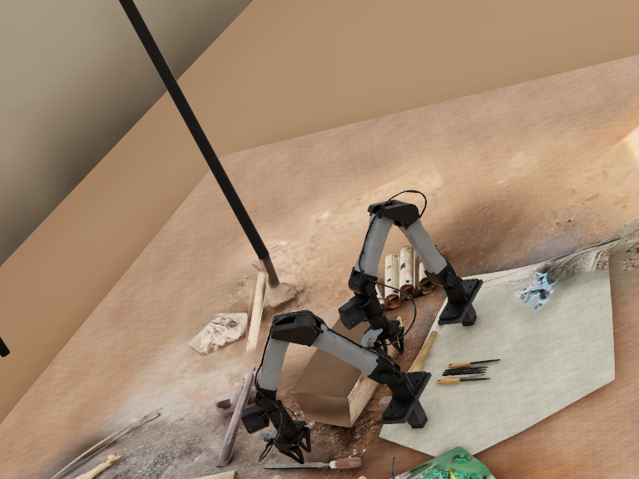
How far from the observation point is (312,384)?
401.1cm

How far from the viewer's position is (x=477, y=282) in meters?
4.11

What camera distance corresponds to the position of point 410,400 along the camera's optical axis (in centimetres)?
370.5

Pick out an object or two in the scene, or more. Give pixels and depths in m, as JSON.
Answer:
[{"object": "tube", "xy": [404, 257], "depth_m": 4.539}, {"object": "grey mat", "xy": [561, 333], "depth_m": 3.782}]

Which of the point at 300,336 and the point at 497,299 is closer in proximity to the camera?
the point at 300,336

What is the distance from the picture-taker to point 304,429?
12.541ft

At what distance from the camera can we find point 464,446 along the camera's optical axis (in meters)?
3.60

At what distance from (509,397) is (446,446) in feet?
0.76

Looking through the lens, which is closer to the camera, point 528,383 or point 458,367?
point 528,383

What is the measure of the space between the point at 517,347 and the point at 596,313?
0.850ft

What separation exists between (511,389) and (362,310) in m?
0.50

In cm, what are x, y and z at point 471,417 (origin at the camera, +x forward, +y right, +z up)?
(370.2, 43.6, -51.2)

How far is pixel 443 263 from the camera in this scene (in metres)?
3.98

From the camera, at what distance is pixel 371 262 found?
384.9 centimetres

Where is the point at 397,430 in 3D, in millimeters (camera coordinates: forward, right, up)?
(3822, 231, -566)

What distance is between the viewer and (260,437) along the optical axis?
3.83 meters

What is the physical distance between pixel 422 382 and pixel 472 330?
0.37 m
